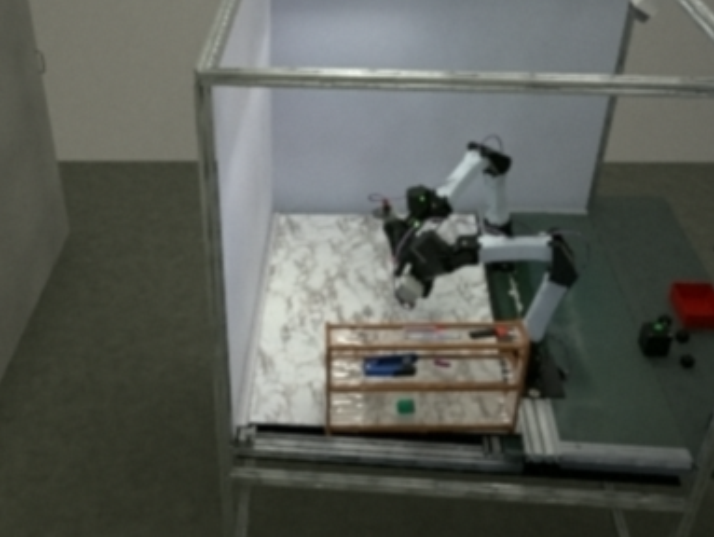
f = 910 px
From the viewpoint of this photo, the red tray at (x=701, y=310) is 2.89 m away.
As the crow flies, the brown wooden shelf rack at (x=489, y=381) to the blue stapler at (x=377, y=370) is 0.28 m.
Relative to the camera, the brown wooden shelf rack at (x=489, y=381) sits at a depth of 2.35 m.
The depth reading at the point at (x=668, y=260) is 3.12 m.
